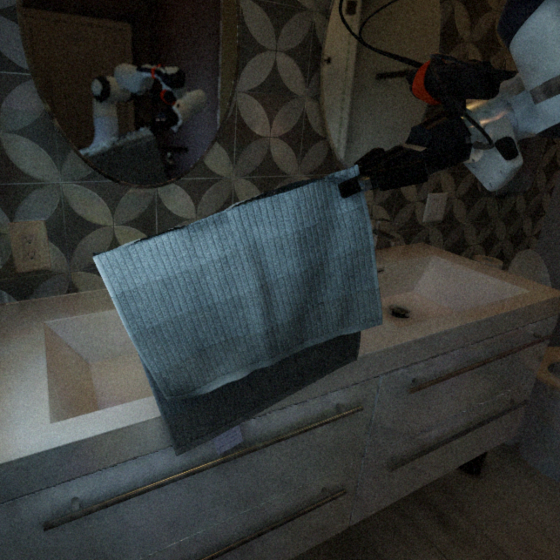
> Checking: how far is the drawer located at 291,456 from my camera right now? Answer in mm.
850 millimetres
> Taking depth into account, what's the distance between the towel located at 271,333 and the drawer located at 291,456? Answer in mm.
389 millimetres
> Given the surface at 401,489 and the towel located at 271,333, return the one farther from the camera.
the surface at 401,489
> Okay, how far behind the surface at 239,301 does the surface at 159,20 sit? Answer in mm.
258 millimetres
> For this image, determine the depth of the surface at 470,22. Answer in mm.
1337 millimetres
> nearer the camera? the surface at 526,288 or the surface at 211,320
the surface at 211,320
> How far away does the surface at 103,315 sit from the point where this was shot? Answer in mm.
890 millimetres
